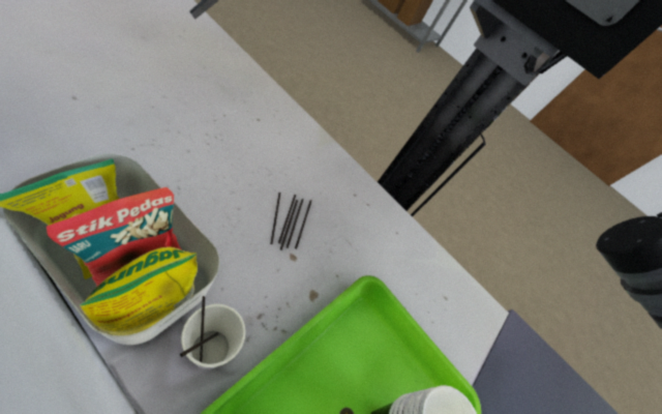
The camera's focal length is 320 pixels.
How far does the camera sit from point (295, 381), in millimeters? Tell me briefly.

Close to 473 mm.

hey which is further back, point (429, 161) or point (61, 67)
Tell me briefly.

My answer is point (429, 161).

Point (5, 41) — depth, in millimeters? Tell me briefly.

I'd estimate 635 mm.

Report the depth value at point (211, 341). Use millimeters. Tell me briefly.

The camera is 462 mm from point (211, 341).

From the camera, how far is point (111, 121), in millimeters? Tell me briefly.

I'd estimate 616 mm.

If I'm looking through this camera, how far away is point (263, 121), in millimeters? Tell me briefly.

I'd estimate 760 mm.

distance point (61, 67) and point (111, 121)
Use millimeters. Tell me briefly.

That's roughly 170 mm.

